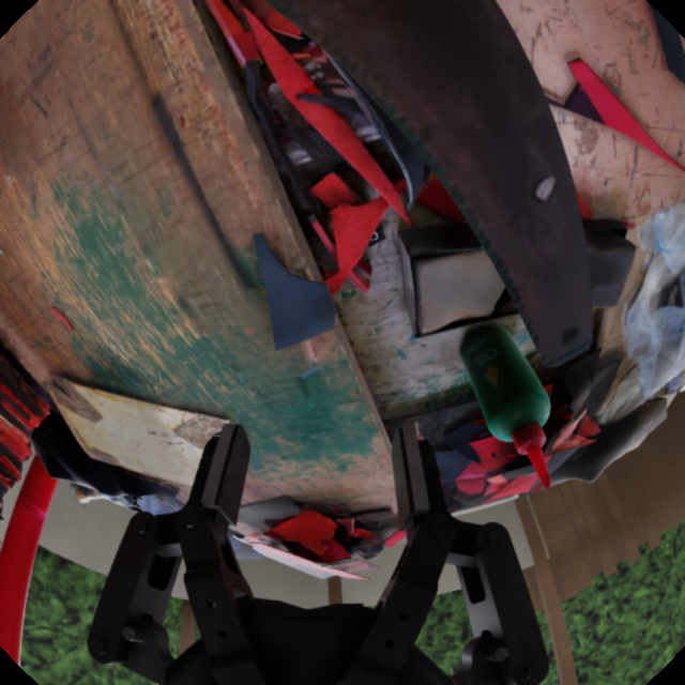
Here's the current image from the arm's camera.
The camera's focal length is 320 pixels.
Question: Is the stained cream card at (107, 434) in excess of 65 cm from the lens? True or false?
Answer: false

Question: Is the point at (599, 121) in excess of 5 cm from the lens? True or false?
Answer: true

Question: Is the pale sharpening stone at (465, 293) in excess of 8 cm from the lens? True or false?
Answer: true

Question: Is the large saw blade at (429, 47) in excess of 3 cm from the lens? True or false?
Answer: true

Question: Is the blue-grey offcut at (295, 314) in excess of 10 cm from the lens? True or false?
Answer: true

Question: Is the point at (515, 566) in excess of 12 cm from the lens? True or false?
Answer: false

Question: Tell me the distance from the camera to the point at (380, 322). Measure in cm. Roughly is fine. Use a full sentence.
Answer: From where the picture was taken, the point at (380, 322) is about 25 cm away.

